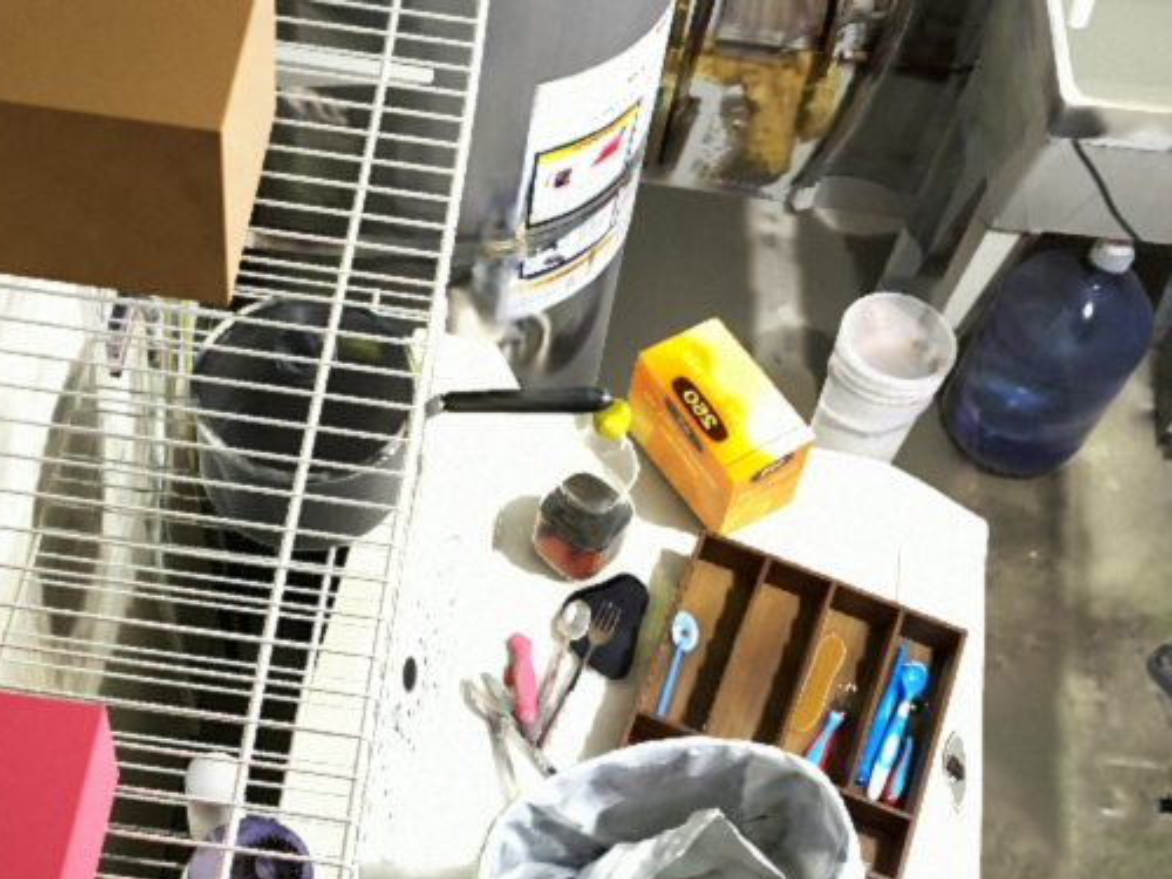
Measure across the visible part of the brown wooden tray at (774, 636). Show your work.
Physical size: about 29.6 cm
Edge pixels: (649, 660), (930, 770)
Size in the image = sqrt((930 - 649)^2 + (770 - 660)^2) = 302 px
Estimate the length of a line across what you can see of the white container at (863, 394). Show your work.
Physical size: about 16.8 cm
Edge pixels: (830, 361), (932, 393)
Size in the image = sqrt((932 - 830)^2 + (393 - 361)^2) = 107 px
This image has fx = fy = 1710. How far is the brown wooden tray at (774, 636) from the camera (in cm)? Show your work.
Distance from the camera = focal length * physical size / size in the image = 1710 * 29.6 / 302 = 167.6 cm
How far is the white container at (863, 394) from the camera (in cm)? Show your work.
Distance from the camera = focal length * physical size / size in the image = 1710 * 16.8 / 107 = 268.5 cm
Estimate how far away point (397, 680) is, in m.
1.620
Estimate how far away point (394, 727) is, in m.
1.608
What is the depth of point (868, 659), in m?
1.779
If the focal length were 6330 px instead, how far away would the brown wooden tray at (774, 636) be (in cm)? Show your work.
Distance from the camera = focal length * physical size / size in the image = 6330 * 29.6 / 302 = 620.4 cm
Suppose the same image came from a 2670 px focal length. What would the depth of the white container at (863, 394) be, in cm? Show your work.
Distance from the camera = focal length * physical size / size in the image = 2670 * 16.8 / 107 = 419.2 cm
